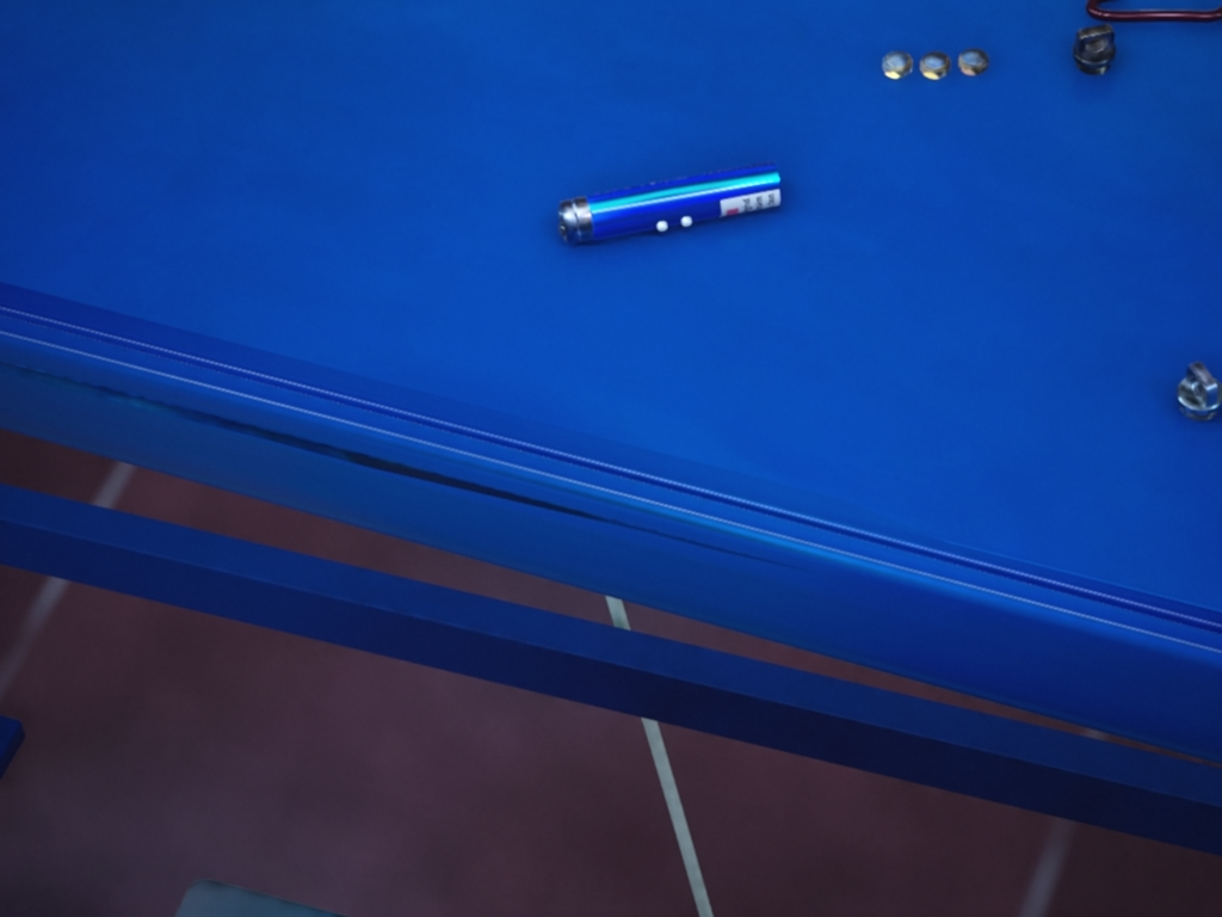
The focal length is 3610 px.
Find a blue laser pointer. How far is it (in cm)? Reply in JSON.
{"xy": [689, 201], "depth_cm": 101.2}
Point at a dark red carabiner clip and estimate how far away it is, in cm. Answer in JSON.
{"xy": [1147, 13], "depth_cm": 106.1}
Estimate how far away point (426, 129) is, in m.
1.05
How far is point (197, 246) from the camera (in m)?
1.02
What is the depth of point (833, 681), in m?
1.68
